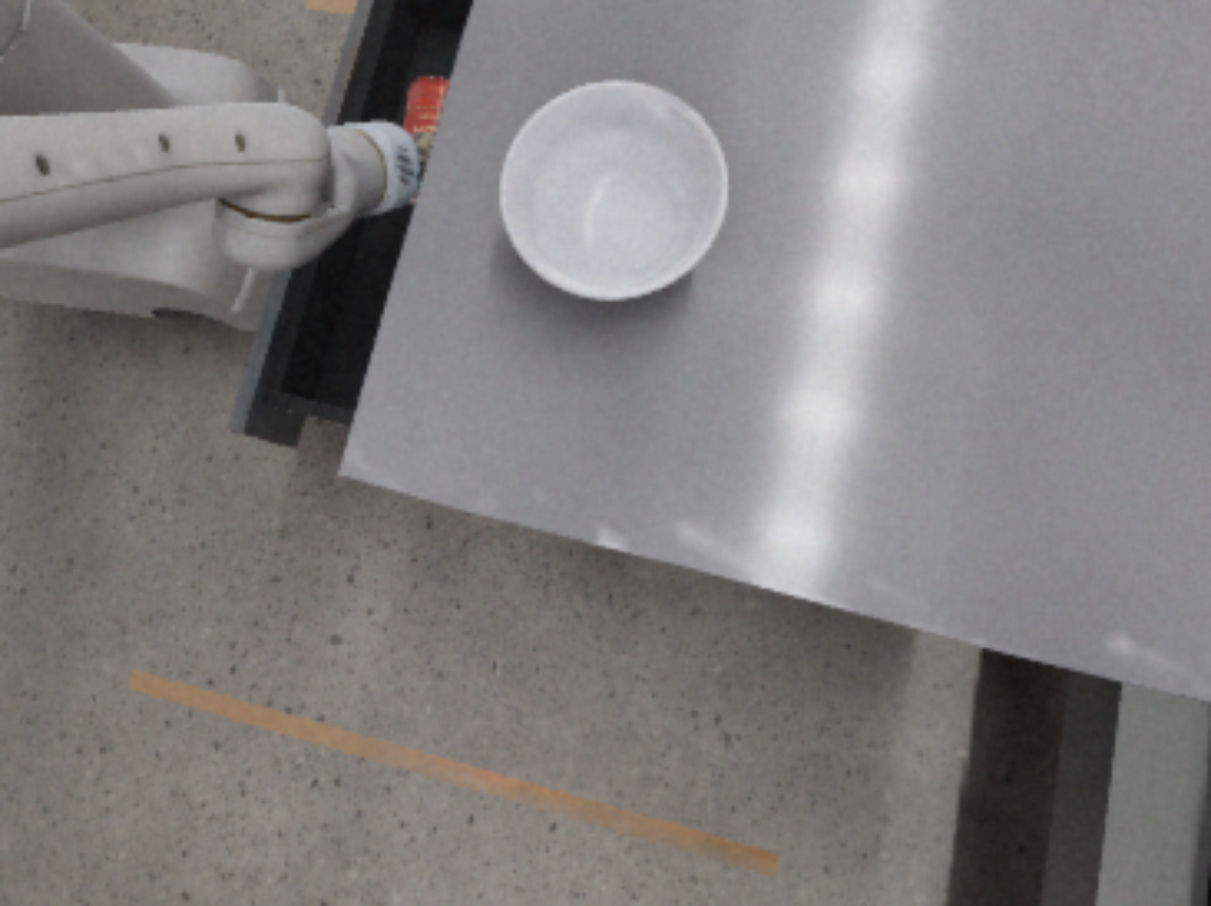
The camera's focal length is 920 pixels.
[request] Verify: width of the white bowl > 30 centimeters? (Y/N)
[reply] N
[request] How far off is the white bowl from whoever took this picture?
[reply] approximately 57.9 centimeters
